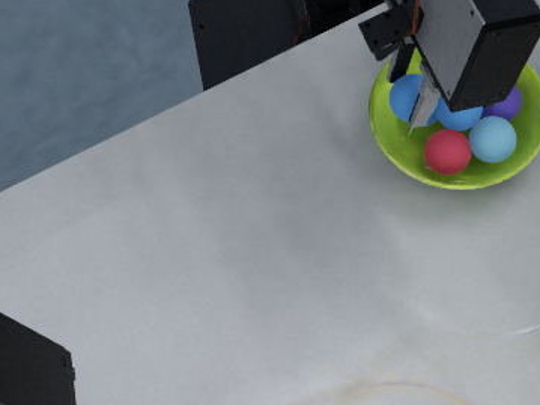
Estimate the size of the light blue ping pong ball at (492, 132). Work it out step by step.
Actual size ≈ 3.8 cm
Endpoints: (492, 116), (492, 162)
Apparent size = 162 − 116 = 46 px
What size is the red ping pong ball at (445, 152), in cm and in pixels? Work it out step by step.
Actual size ≈ 3.9 cm
Endpoints: (424, 152), (470, 152)
Apparent size = 470 − 424 = 46 px
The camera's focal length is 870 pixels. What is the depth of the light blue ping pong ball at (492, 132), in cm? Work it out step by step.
Depth = focal length × actual size ÷ apparent size = 870 × 3.8 ÷ 46 = 71.9 cm
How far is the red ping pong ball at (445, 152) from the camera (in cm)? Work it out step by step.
Depth = focal length × actual size ÷ apparent size = 870 × 3.9 ÷ 46 = 73.8 cm
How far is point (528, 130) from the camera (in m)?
0.753
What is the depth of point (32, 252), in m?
0.784
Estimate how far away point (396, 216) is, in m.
0.754
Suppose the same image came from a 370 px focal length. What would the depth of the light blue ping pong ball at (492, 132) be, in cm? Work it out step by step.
Depth = focal length × actual size ÷ apparent size = 370 × 3.8 ÷ 46 = 30.6 cm
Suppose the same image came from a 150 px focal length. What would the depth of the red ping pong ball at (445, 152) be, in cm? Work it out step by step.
Depth = focal length × actual size ÷ apparent size = 150 × 3.9 ÷ 46 = 12.7 cm
